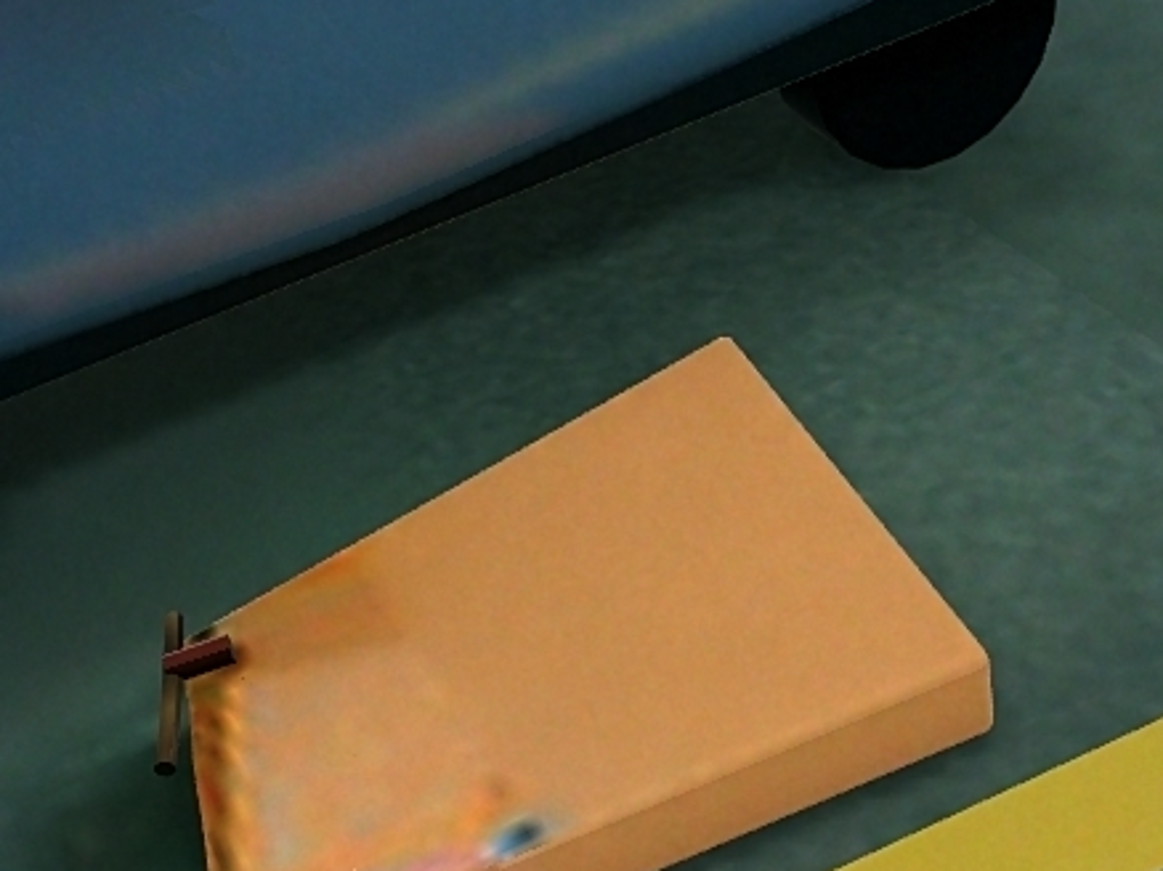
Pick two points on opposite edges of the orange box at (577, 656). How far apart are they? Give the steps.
True size ≈ 22.9 cm
Edges: (202, 821), (880, 523)
Size in the image = sqrt((880 - 202)^2 + (821 - 523)^2) = 741 px
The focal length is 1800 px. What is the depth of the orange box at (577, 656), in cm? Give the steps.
Depth = focal length * true size / size in the image = 1800 * 22.9 / 741 = 55.6 cm
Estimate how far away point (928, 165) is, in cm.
77.8
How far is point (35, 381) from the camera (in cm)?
61.8
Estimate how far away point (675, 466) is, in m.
0.61
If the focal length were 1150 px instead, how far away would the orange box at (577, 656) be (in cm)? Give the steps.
Depth = focal length * true size / size in the image = 1150 * 22.9 / 741 = 35.5 cm
